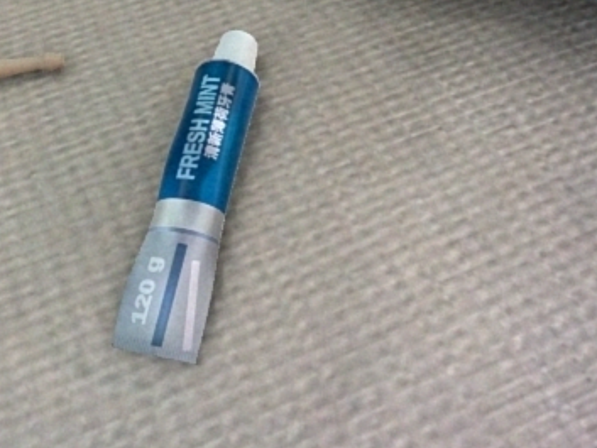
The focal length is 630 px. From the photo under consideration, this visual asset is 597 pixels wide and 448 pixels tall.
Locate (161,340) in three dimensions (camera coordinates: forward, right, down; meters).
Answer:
(0.281, -0.062, 0.052)

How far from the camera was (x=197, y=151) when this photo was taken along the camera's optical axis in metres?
0.311

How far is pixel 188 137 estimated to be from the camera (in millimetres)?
315

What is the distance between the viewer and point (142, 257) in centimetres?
29.5

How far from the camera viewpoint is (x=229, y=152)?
0.317 metres

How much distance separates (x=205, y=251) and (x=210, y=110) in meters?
0.076

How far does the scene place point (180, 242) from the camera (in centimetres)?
29.5

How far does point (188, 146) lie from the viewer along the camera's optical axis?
1.026 feet

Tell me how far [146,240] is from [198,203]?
31mm

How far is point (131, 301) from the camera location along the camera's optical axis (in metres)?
0.287

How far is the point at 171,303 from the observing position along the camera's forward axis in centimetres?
28.6

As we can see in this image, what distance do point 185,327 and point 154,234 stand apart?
4.8cm

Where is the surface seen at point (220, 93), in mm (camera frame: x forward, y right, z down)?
(325, -42, -69)
